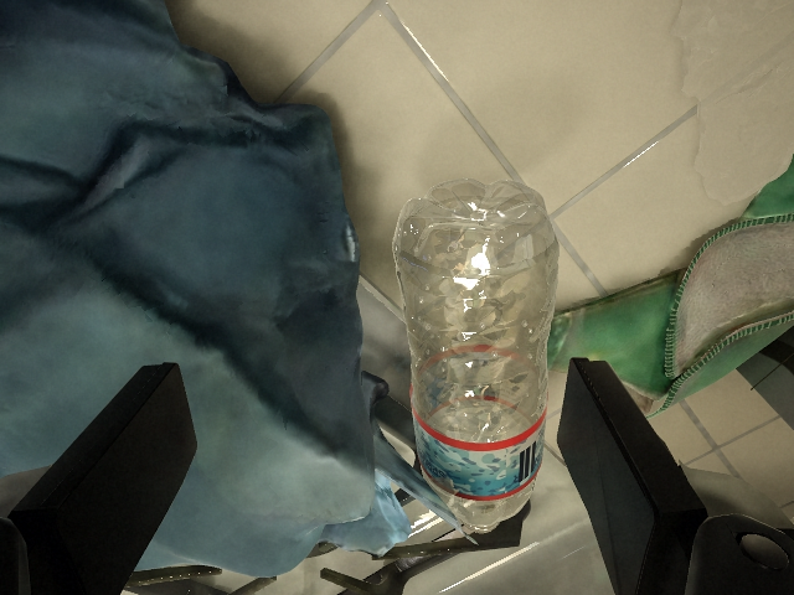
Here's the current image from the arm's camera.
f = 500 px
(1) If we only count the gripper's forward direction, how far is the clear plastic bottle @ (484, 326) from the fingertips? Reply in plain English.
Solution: Around 6.0 cm forward.
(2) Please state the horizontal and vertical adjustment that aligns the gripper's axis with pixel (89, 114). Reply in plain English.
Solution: In the tool frame, pointing the fingers straight at pixel (89, 114) calls for a shift of 9.2 cm left and 4.5 cm up.
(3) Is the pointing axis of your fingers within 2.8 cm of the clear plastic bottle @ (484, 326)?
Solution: no
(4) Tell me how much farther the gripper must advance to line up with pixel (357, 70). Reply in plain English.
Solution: Estimated 10.8 cm.
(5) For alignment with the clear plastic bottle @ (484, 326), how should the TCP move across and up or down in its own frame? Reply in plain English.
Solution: It's 3.3 cm right and 2.2 cm down in the gripper's frame.
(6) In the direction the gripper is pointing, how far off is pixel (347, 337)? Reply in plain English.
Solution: Roughly 7.8 cm.
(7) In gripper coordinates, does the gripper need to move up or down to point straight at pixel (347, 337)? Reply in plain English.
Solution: In the end effector's frame, pointing straight at pixel (347, 337) requires the gripper to move down.
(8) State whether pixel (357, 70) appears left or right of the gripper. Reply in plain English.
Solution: My answer: left.
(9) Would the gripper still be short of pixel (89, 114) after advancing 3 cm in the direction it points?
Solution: yes
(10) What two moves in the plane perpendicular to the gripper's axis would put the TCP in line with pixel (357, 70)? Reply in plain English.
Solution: The alignment correction needed for pixel (357, 70) in the tool frame is 1.1 cm left and 5.7 cm up.
